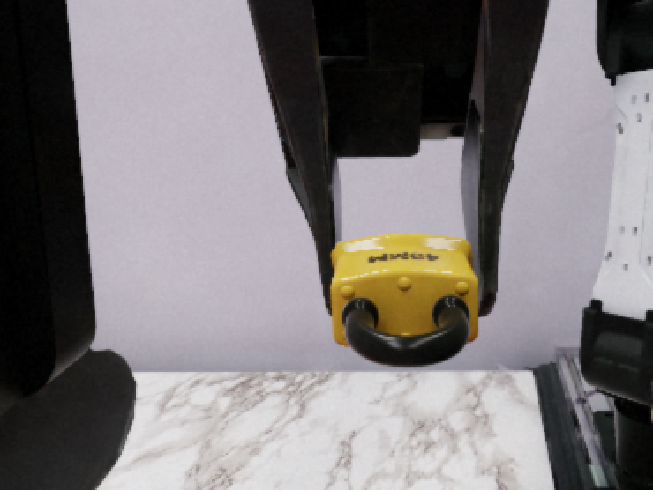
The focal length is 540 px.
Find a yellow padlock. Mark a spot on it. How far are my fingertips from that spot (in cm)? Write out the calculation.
Where the fingertips would meet: pixel (399, 347), depth ≈ 10.8 cm
Yellow padlock: pixel (396, 288), depth ≈ 15.9 cm
Ahead = object depth − fingertip depth = 15.9 − 10.8 = 5.1 cm
Right of the fingertips ≈ 0.1 cm
Down from the fingertips ≈ -0.4 cm
Distance = √(ahead² + right² + down²) = √(5.1² + 0.1² + (-0.4)²) = 5.1 cm
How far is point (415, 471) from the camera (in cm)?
52.6
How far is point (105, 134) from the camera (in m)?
0.851
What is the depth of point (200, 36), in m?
0.804
